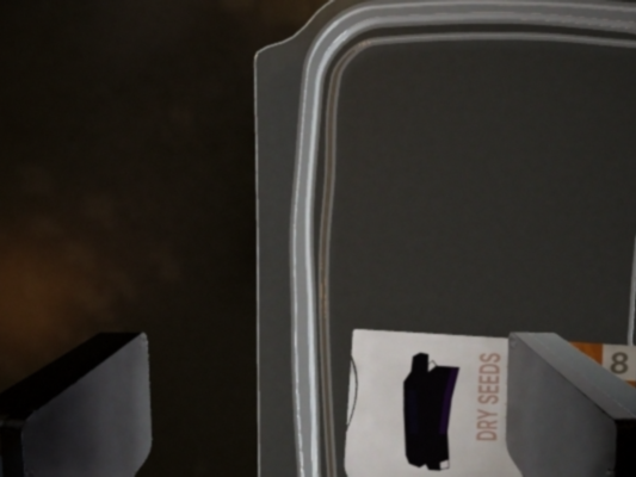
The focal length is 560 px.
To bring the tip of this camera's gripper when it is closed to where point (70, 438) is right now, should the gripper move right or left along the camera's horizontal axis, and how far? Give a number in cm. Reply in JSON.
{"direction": "left", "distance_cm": 3.2}

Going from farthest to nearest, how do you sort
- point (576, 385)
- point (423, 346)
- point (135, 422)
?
1. point (423, 346)
2. point (135, 422)
3. point (576, 385)

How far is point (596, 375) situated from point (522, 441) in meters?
0.022

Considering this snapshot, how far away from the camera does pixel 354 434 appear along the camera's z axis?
173mm

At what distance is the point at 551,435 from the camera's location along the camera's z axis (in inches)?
2.95

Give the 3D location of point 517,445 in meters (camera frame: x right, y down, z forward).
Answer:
(0.033, 0.034, 0.090)

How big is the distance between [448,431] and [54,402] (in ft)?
0.440

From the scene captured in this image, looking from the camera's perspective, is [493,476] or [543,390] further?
[493,476]

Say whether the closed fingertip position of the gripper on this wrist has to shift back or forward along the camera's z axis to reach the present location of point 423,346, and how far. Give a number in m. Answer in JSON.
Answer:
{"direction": "forward", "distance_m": 0.067}

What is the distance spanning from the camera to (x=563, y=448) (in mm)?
71

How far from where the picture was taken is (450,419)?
0.563 ft

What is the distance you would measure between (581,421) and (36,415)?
6.2cm

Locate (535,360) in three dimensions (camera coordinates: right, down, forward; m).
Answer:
(0.032, 0.018, 0.081)

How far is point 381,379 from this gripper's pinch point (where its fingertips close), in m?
0.073

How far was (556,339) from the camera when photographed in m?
0.088

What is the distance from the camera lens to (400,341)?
0.170m

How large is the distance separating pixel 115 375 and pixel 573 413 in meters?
0.064

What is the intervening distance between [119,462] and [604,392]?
2.70 inches

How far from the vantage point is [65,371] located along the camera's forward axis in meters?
0.076

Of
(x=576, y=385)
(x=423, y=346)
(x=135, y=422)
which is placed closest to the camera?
(x=576, y=385)

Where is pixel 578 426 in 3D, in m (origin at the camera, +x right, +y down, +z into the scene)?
(0.032, 0.023, 0.066)

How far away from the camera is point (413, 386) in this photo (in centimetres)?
17.1

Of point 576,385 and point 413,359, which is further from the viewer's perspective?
point 413,359

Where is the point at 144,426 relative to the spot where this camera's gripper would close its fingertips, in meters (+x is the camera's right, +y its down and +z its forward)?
(-0.031, 0.006, -0.007)

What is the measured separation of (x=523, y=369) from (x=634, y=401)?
0.024 m

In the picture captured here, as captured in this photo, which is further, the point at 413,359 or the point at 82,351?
the point at 413,359

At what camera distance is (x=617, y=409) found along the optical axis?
0.060 m
